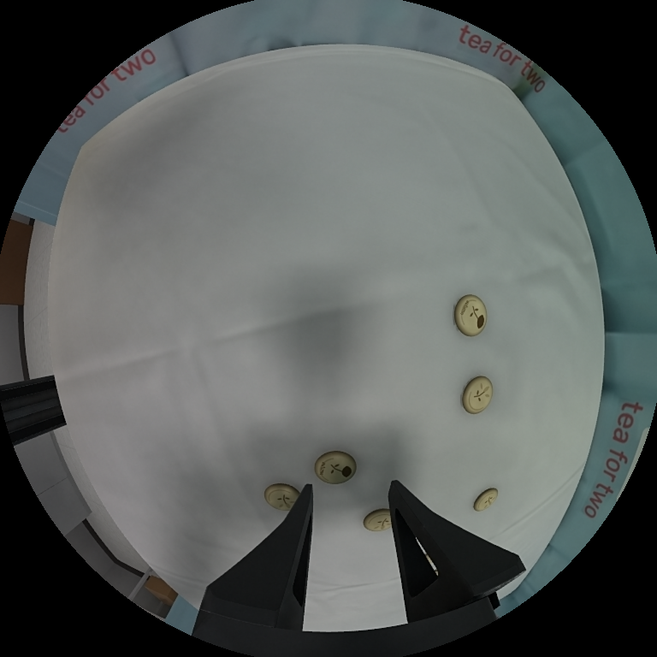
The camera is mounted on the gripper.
forward reach from fingertips to the beige disc at [335, 470]: 20 mm
the spot at pixel [483, 388] vertical alignment error from the gripper axis, hand camera: Up by 39 mm
camera range to the spot at pixel [483, 388]: 118 mm
